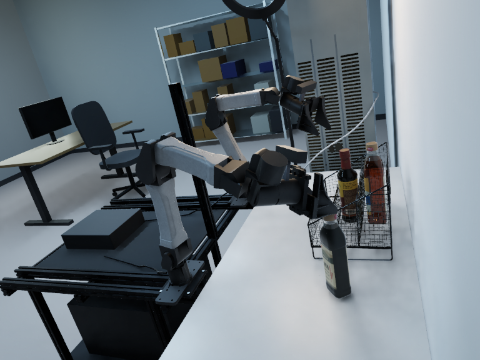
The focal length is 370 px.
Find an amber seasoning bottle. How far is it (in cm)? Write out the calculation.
Location: (374, 179)
Endpoints: (363, 173), (384, 171)
Apparent size = √((384 - 363)² + (173 - 171)²) = 21 px
Real size ≈ 6.0 cm
Distance from the camera = focal length · real size / apparent size = 370 · 6.0 / 21 = 105.7 cm
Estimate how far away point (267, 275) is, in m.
1.10
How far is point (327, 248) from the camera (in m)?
0.90
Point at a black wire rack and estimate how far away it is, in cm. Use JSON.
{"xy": [360, 182], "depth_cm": 117.7}
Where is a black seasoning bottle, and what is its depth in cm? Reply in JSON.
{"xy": [330, 234], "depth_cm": 88.3}
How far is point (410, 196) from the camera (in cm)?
106.0
